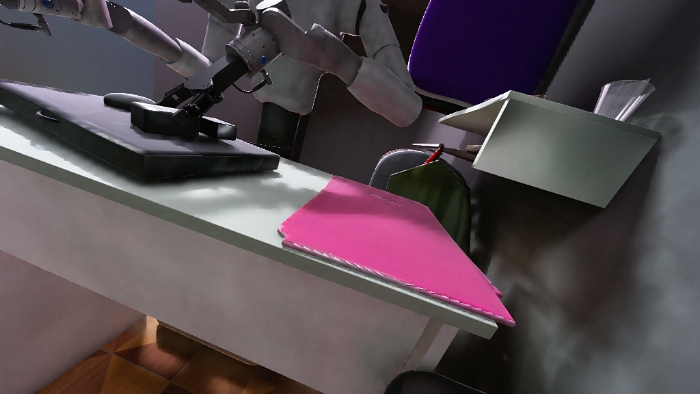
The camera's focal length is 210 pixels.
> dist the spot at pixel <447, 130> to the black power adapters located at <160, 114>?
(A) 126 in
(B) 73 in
B
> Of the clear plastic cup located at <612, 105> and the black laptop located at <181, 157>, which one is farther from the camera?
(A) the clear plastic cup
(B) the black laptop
A
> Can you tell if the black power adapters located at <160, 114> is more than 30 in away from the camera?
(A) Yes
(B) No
B
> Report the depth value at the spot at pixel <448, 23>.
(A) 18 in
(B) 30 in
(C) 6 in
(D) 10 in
B
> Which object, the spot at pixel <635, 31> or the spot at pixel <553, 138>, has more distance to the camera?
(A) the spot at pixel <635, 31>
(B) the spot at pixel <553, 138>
A
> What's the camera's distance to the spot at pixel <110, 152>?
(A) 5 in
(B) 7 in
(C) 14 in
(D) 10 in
D
